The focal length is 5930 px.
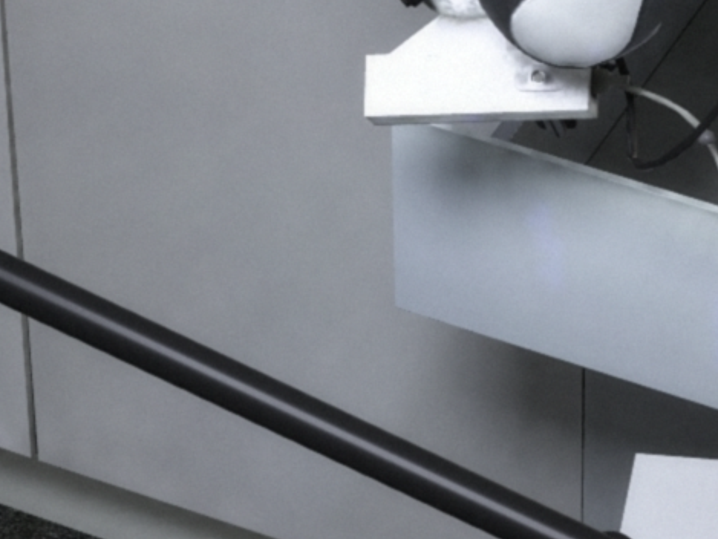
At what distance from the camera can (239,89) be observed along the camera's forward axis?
403.9cm

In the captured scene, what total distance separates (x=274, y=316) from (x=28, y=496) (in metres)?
0.424

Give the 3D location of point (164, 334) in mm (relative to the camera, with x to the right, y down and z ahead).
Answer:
(-94, 31, 2870)

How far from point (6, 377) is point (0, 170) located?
200 millimetres

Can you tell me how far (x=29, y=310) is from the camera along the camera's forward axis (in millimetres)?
2884

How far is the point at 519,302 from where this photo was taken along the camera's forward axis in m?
3.618

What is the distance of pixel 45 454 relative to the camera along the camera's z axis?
4.365 metres

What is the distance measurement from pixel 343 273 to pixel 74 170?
212 millimetres

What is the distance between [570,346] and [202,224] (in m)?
0.574

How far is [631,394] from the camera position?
4.042 m

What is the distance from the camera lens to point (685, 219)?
351.0cm

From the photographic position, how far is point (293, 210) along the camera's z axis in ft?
13.411

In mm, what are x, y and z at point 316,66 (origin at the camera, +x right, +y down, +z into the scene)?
(-29, -136, 3992)

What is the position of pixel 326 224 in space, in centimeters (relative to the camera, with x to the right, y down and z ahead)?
(-2.2, -3.1, 408.1)

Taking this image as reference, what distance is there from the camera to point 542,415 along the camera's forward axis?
409.8cm

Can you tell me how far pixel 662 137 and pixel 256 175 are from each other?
0.421m

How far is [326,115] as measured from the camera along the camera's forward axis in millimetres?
4016
